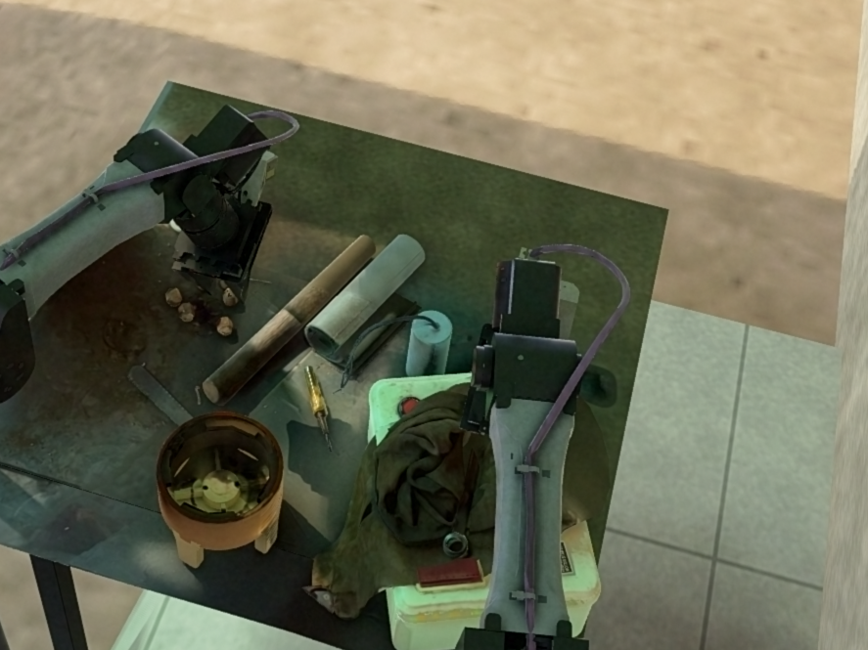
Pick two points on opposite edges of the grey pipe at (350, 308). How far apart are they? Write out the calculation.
Actual span ≈ 19.3 cm
Endpoints: (313, 346), (417, 242)
Apparent span = sqrt((417 - 313)^2 + (346 - 242)^2) = 147 px
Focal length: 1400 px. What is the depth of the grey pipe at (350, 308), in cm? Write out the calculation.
Distance from the camera = focal length * actual span / apparent span = 1400 * 19.3 / 147 = 183.8 cm
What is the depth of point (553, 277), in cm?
118.8
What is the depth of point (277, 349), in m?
1.710
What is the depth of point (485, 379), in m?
1.124
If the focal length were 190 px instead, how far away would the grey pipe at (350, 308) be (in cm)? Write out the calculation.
Distance from the camera = focal length * actual span / apparent span = 190 * 19.3 / 147 = 24.9 cm
